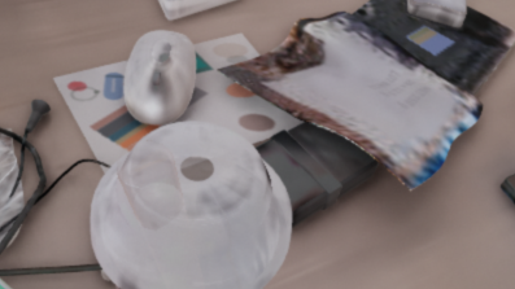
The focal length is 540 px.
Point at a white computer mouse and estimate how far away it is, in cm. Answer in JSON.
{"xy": [158, 104], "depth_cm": 49.9}
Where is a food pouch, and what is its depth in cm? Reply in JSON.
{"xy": [365, 108], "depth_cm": 52.6}
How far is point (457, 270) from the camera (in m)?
0.48
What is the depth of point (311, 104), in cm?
51.9
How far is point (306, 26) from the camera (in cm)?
63.1
